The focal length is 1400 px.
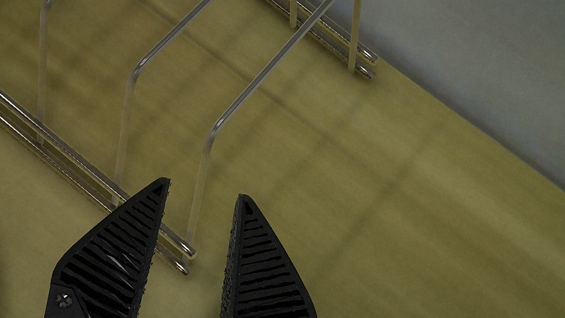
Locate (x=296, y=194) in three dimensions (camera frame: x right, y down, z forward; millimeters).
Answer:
(5, 13, 520)

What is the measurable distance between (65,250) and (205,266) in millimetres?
51

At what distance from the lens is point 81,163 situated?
1.622 ft

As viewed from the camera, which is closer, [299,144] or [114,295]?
[114,295]

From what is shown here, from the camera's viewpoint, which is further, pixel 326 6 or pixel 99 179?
pixel 99 179

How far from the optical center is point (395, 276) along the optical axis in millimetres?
512

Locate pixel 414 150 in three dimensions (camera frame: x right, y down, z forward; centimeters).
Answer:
(5.0, -0.3, 53.1)

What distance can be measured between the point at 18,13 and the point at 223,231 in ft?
0.386

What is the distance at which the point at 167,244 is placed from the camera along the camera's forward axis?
50.9 cm

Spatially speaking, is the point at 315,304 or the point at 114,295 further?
the point at 315,304

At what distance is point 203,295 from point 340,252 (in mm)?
53

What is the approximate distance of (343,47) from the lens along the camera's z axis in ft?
1.773

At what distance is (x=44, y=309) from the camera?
1.627ft

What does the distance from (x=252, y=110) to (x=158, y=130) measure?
0.119ft

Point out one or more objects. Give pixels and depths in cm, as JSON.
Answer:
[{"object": "wire plate rack", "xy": [178, 240], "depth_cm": 48.7}]

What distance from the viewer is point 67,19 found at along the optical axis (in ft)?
1.769

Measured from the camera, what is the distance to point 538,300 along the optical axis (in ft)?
1.682

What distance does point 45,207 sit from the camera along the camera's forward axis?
1.673ft
